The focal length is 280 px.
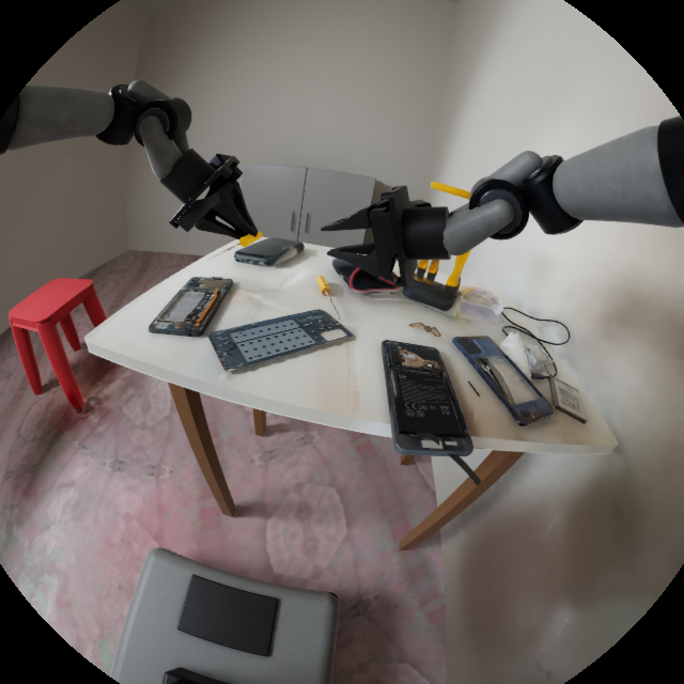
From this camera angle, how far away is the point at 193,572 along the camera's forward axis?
414mm

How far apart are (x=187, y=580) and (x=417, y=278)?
785mm

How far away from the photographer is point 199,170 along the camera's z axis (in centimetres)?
24.9

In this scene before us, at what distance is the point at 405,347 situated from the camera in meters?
0.33

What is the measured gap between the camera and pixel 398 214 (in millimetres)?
247

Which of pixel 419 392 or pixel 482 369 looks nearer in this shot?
pixel 419 392

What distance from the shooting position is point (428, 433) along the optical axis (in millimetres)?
222

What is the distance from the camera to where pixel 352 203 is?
66.00 inches

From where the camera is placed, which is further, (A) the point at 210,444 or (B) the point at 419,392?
(A) the point at 210,444

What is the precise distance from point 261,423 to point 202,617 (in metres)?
0.68

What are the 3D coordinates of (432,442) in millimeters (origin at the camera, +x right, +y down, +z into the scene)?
(75, 84, 214)

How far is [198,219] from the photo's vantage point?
11.11 inches

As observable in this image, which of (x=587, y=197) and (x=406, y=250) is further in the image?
(x=406, y=250)

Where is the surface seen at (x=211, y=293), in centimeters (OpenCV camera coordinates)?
(-18.3, -6.8, 35.9)

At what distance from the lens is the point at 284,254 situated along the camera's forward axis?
51.1cm

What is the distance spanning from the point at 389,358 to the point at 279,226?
69.54 inches

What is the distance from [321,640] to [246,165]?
225.7cm
